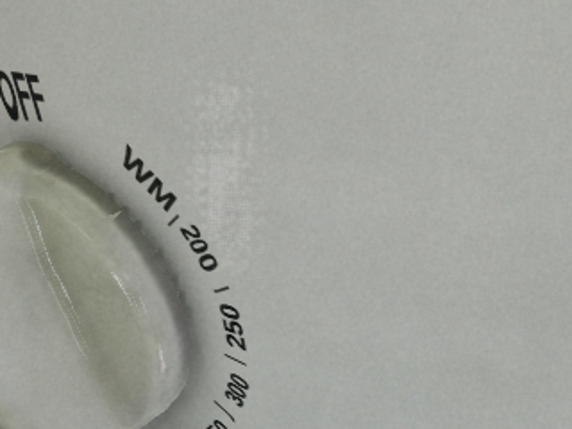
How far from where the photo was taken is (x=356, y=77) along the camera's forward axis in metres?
0.142

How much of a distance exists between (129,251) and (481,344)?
0.186 feet

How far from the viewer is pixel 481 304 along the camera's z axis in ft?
0.482

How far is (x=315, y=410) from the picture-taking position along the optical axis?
0.580ft

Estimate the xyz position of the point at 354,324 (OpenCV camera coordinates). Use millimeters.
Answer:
(10, 15, 162)

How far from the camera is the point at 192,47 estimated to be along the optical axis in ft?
0.512

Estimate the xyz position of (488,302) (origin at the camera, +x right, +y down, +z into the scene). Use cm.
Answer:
(2.5, 1.1, 14.6)

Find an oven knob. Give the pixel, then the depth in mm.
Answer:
[13,247], 180 mm

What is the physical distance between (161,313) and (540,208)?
67mm

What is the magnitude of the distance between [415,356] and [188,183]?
0.134 ft

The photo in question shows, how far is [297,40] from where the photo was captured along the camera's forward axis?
0.474ft

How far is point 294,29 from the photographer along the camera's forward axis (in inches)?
5.67

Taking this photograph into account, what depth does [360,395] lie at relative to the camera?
0.169 m

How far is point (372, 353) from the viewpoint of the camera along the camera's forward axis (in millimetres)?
163
